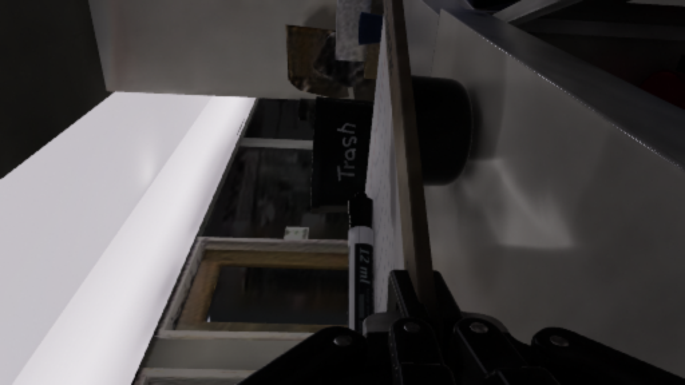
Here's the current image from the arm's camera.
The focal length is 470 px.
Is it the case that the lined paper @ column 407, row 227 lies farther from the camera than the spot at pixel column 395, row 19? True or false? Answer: False.
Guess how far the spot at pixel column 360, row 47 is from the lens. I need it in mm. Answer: 1211 millimeters.
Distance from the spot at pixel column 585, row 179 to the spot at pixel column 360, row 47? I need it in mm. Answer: 1012 millimeters.
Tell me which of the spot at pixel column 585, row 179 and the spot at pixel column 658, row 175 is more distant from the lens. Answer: The spot at pixel column 585, row 179.
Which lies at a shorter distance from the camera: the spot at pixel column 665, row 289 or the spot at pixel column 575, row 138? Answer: The spot at pixel column 665, row 289.
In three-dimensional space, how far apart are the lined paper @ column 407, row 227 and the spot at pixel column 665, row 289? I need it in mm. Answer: 131 millimeters.
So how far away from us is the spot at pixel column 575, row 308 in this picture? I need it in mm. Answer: 280 millimeters.
